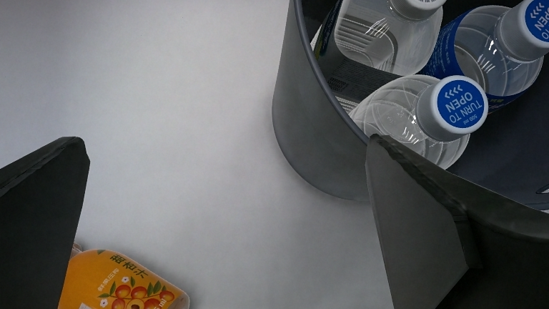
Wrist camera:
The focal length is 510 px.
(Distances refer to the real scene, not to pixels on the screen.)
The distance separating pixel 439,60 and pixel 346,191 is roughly 11.1 centimetres.
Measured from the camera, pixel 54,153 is 12.8 centimetres away.
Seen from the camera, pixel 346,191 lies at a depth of 36.7 centimetres.
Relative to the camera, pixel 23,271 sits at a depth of 11.1 centimetres.
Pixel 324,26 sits 37.6 centimetres from the camera.
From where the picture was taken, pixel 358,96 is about 38.1 centimetres away.
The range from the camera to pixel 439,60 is 31.7 centimetres.
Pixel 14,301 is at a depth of 10.7 centimetres.
